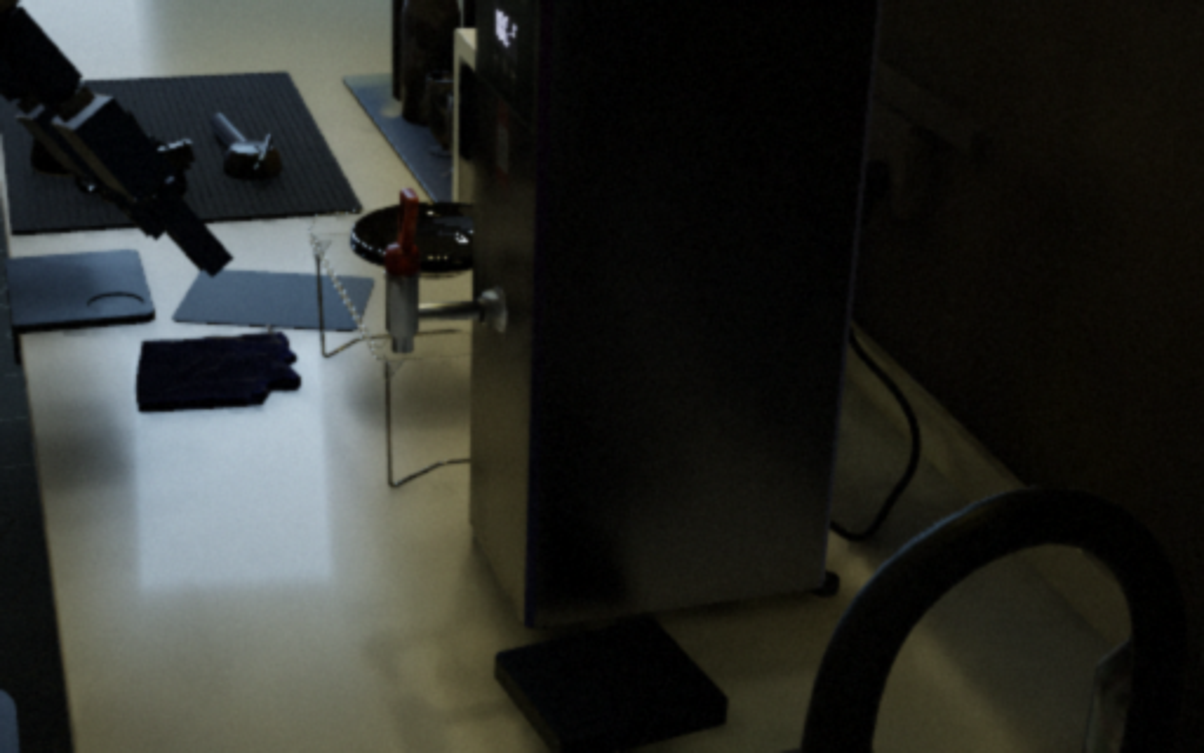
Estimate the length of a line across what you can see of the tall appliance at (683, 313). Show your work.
Real span ≈ 36.0 cm
Edge pixels: (385, 290), (851, 326)
Apparent span = √((851 − 385)² + (326 − 290)²) = 467 px
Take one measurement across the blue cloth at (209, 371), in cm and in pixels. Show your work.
Real span ≈ 16.2 cm
Edge pixels: (136, 381), (296, 361)
Apparent span = √((296 − 136)² + (381 − 361)²) = 161 px
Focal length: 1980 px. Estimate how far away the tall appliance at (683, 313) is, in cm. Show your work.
Distance = focal length × real span ÷ apparent span = 1980 × 36.0 ÷ 467 = 152.6 cm
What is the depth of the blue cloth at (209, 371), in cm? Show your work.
Distance = focal length × real span ÷ apparent span = 1980 × 16.2 ÷ 161 = 199.2 cm
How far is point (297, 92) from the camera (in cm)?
283.6
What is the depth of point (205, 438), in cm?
185.8
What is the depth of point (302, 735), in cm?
143.7
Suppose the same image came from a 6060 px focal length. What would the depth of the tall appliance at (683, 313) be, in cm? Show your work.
Distance = focal length × real span ÷ apparent span = 6060 × 36.0 ÷ 467 = 467.2 cm
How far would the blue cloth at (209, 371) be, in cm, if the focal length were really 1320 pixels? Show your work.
Distance = focal length × real span ÷ apparent span = 1320 × 16.2 ÷ 161 = 132.8 cm
